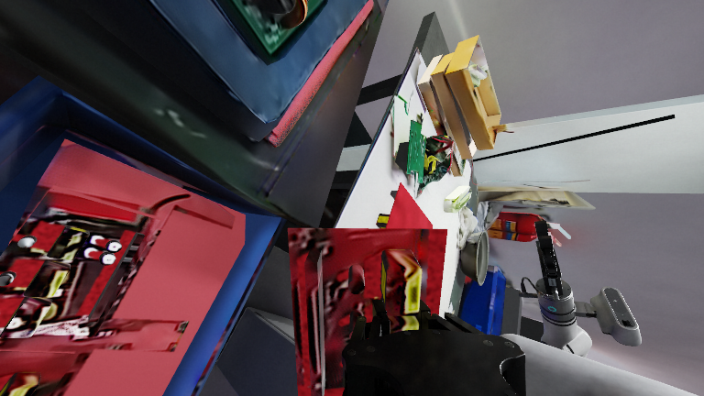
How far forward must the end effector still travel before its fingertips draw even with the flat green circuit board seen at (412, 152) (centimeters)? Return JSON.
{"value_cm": 24.7}

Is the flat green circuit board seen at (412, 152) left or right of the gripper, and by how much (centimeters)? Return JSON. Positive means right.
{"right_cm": 9.3}

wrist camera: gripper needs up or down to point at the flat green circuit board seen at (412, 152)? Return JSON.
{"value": "up"}

